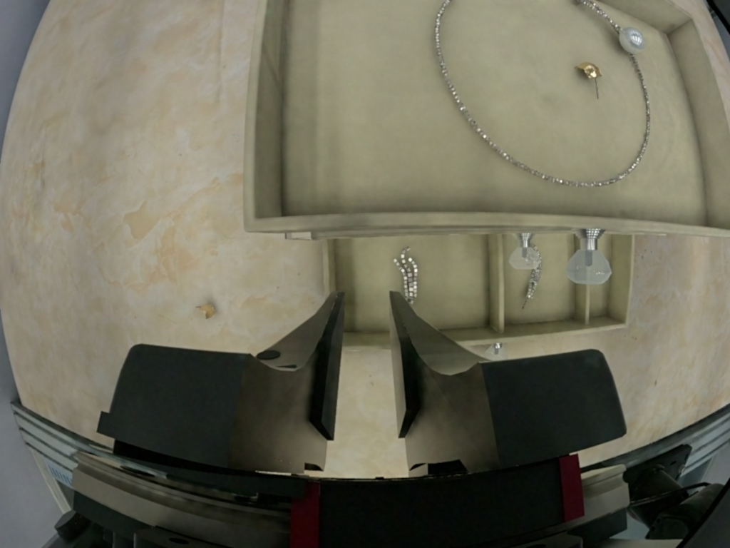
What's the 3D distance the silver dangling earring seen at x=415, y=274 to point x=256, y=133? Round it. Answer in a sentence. distance from the silver dangling earring seen at x=415, y=274 to point x=256, y=133 is roughly 0.15 meters
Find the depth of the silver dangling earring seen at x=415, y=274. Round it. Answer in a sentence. By my estimate, the silver dangling earring seen at x=415, y=274 is 0.21 meters from the camera.
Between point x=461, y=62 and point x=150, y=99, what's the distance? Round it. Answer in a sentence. The 3D distance between point x=461, y=62 and point x=150, y=99 comes to 0.26 meters.
